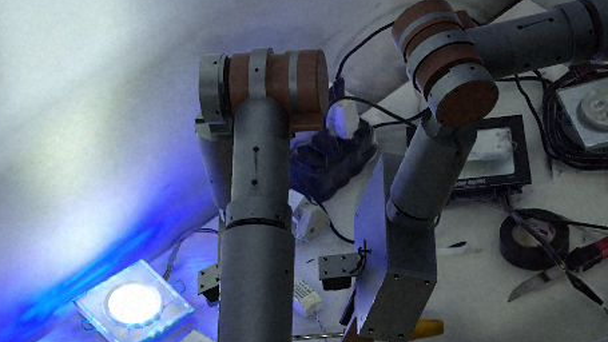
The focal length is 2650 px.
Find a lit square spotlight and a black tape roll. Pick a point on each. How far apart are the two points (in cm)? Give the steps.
Lit square spotlight: at (119, 307), depth ≈ 249.0 cm
Black tape roll: at (509, 226), depth ≈ 253.8 cm
Offset in the image plane ≈ 37.9 cm
Depth offset = 253.8 - 249.0 = 4.8 cm
Total distance = √(offset in the image plane² + depth offset²) = √(37.9² + 4.8²) = 38.2 cm
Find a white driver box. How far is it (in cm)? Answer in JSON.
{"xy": [309, 303], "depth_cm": 248.6}
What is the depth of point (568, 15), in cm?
217.0
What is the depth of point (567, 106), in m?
2.644
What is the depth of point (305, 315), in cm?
249.0
